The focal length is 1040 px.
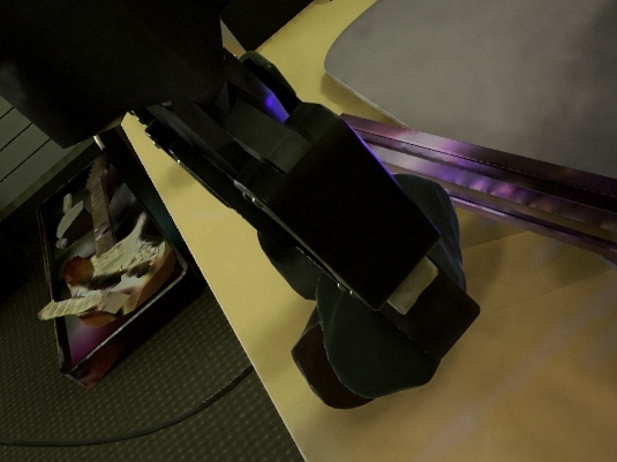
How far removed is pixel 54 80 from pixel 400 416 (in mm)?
259

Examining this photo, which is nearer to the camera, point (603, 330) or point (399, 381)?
point (399, 381)

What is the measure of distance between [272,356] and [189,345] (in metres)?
1.71

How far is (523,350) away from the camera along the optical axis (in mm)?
442

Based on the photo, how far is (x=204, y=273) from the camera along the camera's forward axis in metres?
0.67

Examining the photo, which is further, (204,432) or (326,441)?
(204,432)

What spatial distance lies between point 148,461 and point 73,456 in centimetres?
26.6

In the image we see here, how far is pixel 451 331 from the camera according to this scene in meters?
0.32

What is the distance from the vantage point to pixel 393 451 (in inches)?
17.47

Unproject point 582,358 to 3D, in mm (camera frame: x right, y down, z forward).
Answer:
(109, 51, 418)

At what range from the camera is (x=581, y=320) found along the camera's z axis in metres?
0.43

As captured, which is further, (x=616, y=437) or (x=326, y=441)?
(x=326, y=441)

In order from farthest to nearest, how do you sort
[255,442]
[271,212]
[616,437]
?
[255,442]
[616,437]
[271,212]

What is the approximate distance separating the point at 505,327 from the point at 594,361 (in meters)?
0.05

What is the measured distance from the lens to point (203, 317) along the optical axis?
228.3 centimetres

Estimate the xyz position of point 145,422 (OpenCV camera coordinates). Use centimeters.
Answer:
(-33.3, 39.2, 211.6)

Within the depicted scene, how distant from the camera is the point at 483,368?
0.45 metres

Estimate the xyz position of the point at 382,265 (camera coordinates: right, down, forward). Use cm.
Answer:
(1.9, 0.9, 26.7)

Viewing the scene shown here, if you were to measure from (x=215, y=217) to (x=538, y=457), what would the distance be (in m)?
0.37

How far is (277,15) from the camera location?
90.2 cm

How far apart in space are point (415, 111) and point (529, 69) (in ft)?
0.25

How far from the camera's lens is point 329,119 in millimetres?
239

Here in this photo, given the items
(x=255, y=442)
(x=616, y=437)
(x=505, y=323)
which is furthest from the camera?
(x=255, y=442)
